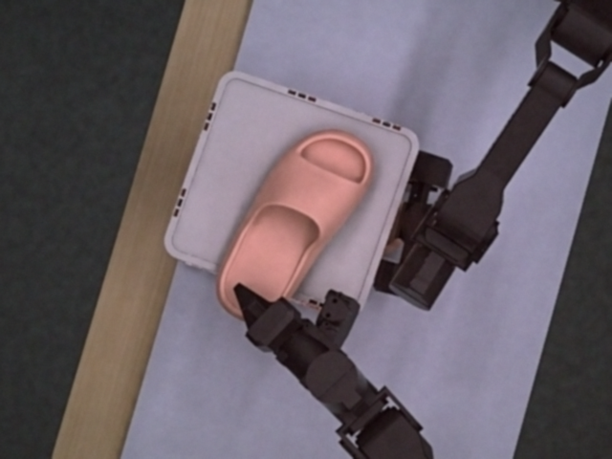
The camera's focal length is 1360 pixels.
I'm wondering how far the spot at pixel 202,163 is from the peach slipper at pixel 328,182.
0.17 metres.
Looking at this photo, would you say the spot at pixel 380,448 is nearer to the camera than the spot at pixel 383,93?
Yes.
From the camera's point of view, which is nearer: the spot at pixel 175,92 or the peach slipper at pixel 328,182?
The peach slipper at pixel 328,182.
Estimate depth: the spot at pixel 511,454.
1.82 metres.
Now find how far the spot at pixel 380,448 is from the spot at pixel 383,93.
0.55 metres.
